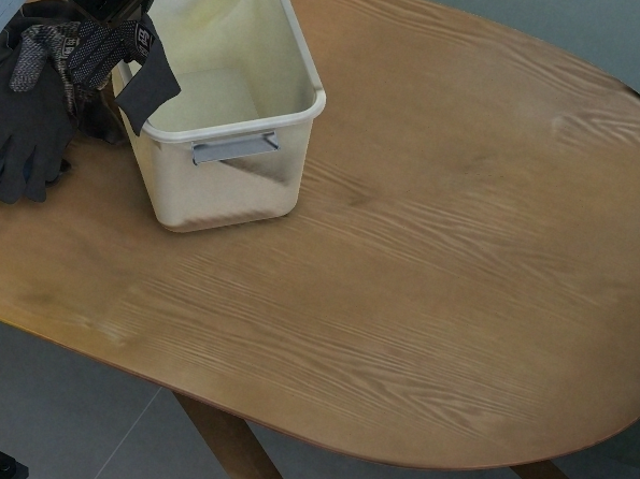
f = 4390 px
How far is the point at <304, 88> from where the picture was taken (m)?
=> 4.28 m.
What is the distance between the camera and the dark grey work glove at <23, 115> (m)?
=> 4.35 m.
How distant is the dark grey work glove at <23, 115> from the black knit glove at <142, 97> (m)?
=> 0.21 m.
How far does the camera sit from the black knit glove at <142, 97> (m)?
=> 4.18 m.
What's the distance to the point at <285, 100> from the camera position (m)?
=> 4.36 m.
